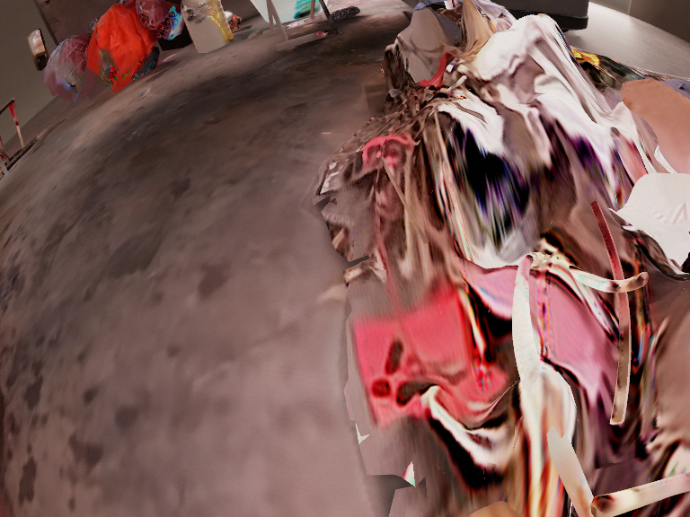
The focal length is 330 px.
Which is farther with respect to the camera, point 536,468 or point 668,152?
point 668,152

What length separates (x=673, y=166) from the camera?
197 millimetres

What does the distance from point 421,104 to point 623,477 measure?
49.4 cm

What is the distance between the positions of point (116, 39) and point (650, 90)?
64.78 inches

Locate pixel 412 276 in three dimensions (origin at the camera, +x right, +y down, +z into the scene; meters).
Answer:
(0.068, 0.018, 0.326)

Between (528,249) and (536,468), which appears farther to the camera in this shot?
(528,249)

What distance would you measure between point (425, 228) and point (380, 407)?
0.583 feet

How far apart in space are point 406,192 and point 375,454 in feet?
0.865

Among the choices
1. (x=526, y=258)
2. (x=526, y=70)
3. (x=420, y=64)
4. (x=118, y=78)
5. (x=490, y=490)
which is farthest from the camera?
(x=118, y=78)

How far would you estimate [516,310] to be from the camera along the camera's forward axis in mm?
208

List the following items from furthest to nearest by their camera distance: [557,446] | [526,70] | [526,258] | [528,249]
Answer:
[526,70] > [528,249] > [526,258] > [557,446]

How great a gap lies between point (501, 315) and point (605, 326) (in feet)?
0.331

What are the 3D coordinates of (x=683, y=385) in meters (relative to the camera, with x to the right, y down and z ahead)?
(0.229, 0.086, 0.127)

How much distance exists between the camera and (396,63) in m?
0.549

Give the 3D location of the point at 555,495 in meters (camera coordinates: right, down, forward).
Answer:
(0.137, 0.155, 0.145)

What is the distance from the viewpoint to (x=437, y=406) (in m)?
0.236

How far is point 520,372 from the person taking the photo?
0.183m

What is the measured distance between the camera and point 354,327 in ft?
1.014

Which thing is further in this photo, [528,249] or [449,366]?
[528,249]

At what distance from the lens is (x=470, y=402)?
242 mm

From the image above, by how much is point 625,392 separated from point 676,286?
0.106 meters

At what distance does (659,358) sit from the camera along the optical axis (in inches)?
6.10

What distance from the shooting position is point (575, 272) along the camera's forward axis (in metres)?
0.247
